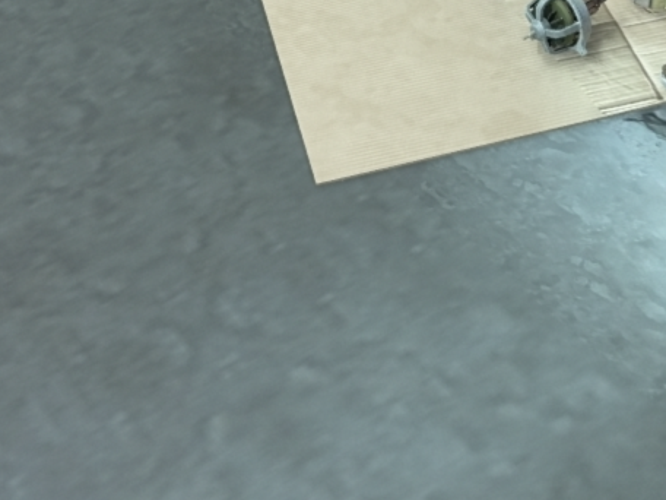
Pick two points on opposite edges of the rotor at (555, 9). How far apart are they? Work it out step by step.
Physical span ~ 10.2 cm
Edges: (531, 0), (591, 24)
Apparent span = sqrt((591 - 531)**2 + (24 - 0)**2) = 65 px
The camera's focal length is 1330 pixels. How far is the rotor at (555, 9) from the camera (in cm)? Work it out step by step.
Depth = focal length * physical span / apparent span = 1330 * 10.2 / 65 = 208.7 cm
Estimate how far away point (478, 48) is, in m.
2.184
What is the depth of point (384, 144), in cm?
204.9
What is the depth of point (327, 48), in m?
2.256
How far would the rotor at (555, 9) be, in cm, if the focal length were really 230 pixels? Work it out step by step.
Depth = focal length * physical span / apparent span = 230 * 10.2 / 65 = 36.1 cm
